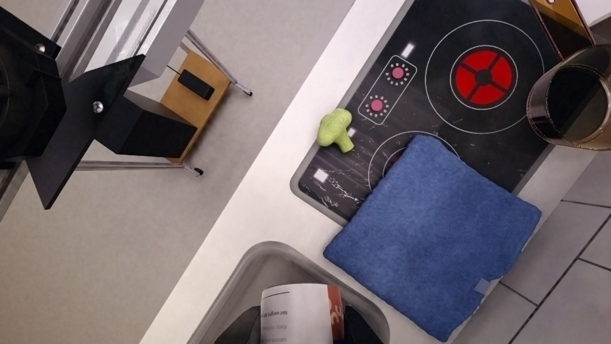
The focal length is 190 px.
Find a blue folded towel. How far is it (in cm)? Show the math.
Pixel: (417, 241)
Opposite edges: (385, 302), (480, 174)
Apparent size = √((480 - 385)² + (302 - 174)²) = 159 px
Physical size ≈ 14.8 cm
Depth = focal length × physical size / apparent size = 190 × 14.8 / 159 = 17.7 cm
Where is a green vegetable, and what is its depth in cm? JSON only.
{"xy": [336, 130], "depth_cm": 16.3}
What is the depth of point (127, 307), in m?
0.96
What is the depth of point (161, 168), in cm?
72.0
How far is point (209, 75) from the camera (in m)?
0.81
